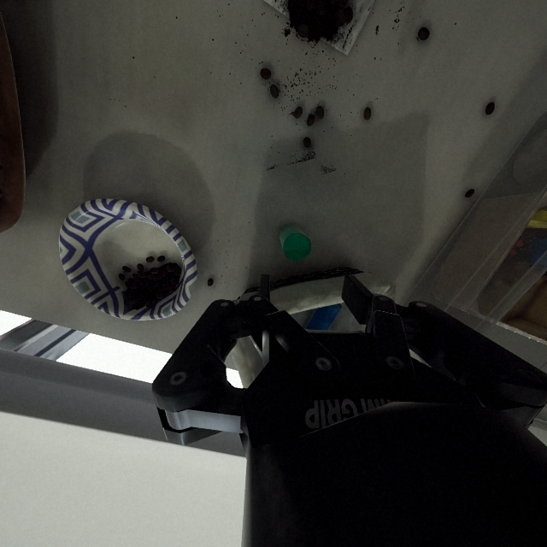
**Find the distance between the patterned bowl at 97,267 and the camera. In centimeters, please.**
25.2 centimeters.

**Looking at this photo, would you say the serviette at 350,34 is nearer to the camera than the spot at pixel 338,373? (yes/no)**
No.

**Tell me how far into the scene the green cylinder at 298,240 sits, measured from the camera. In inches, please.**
7.9 inches.

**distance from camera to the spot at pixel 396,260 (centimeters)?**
27.6 centimeters.

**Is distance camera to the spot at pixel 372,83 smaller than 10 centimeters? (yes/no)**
No.

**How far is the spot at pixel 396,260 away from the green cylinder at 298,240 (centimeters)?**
16.2 centimeters.

